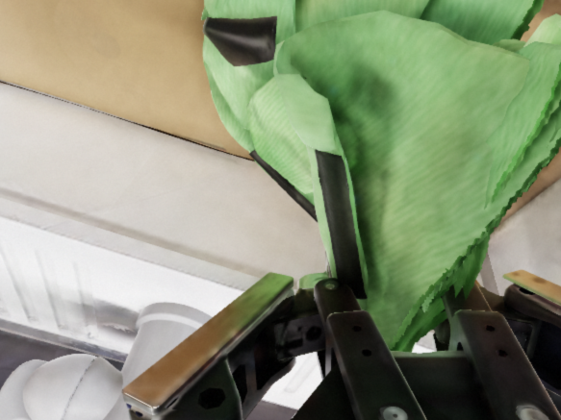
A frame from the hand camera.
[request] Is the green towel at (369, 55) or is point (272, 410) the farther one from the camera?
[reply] point (272, 410)
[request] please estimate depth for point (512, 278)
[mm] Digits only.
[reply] 114
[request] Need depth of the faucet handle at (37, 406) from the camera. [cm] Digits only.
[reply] 15.8
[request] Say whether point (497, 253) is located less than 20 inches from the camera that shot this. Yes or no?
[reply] Yes.
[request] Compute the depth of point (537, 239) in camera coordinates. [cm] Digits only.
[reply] 19.7
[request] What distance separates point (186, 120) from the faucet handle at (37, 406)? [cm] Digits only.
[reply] 16.2
